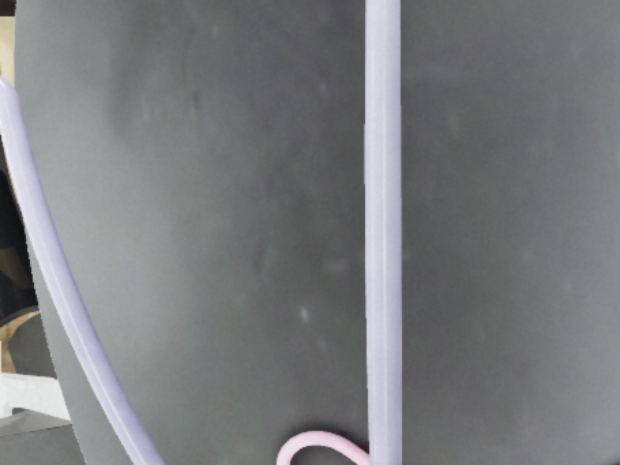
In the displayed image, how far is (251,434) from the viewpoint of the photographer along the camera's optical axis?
0.25 meters

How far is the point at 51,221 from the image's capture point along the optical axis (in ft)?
0.35

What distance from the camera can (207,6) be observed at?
0.23 meters

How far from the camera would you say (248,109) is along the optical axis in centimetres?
22.7

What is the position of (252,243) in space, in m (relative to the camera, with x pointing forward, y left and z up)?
(0.233, 0.027, -0.005)

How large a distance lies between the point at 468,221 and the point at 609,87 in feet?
0.26

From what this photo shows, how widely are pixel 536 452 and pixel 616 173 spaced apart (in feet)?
0.41

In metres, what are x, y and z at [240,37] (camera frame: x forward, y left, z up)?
(0.226, 0.036, 0.094)

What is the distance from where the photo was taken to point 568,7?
0.16 meters

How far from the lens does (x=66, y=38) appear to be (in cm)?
28.5

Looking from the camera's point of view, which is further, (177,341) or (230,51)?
(177,341)

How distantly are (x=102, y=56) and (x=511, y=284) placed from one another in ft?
0.85

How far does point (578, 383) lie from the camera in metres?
0.18

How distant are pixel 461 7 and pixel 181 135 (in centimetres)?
15.0

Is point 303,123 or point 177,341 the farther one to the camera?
point 177,341

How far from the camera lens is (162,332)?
0.868ft

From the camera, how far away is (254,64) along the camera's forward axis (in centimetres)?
22.4

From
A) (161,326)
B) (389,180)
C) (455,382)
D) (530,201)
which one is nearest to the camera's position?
(389,180)

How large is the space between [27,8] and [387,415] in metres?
0.37

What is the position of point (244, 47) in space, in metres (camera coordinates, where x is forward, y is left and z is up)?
(0.226, 0.034, 0.089)

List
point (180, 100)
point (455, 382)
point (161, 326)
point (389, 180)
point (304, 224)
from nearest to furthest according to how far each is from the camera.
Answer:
point (389, 180), point (455, 382), point (304, 224), point (180, 100), point (161, 326)

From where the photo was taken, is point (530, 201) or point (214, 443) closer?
point (530, 201)

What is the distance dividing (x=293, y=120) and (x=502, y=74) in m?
0.09
